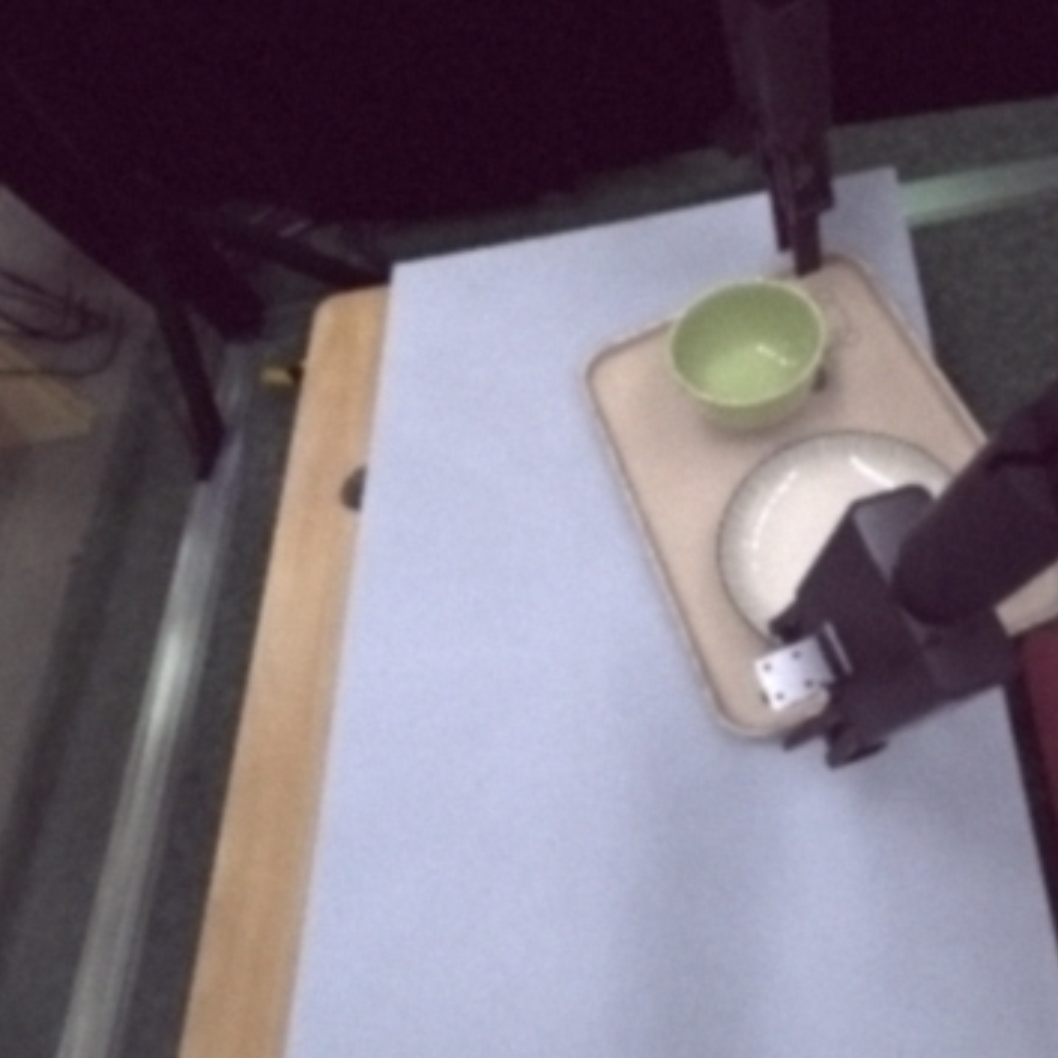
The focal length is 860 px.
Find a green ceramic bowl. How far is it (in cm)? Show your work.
Location: (727, 357)
Edge pixels: (695, 403), (804, 293)
Size in the image = √((804 − 695)² + (403 − 293)²) = 155 px
Real size ≈ 12.6 cm
Distance from the camera = focal length × real size ÷ size in the image = 860 × 12.6 ÷ 155 = 69.9 cm
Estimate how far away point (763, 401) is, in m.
0.641
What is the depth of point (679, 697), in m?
0.627
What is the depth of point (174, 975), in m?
1.257
